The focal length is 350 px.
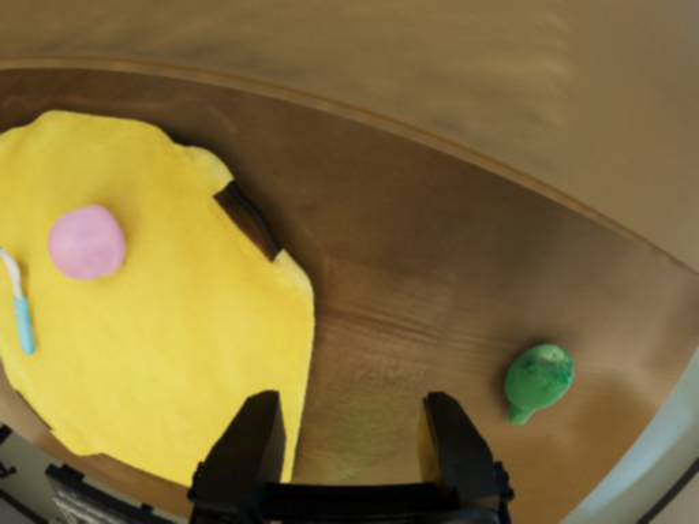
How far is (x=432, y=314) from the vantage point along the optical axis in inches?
7.40

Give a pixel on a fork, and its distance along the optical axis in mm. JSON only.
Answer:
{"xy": [23, 309], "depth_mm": 178}

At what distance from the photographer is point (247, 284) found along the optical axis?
0.175 m

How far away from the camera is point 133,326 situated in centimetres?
18.9

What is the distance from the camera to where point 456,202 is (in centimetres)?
16.8

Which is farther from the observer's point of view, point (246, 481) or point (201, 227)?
point (201, 227)

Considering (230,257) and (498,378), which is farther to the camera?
(498,378)

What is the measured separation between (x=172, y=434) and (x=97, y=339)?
0.092 metres

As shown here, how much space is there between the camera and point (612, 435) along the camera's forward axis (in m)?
0.236

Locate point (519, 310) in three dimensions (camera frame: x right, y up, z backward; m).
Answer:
(0.101, -0.029, -0.188)

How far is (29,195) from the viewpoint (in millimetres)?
159

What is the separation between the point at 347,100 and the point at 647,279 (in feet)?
0.853

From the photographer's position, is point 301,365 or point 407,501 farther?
point 301,365

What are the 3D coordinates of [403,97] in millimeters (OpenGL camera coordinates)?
(6, 19, -36)

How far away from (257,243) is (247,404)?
77 millimetres

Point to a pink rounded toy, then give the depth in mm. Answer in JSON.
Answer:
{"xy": [86, 231], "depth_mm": 140}

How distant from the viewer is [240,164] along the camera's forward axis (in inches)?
6.34

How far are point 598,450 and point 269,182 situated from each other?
36.9 centimetres

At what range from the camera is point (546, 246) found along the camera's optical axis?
0.175 metres
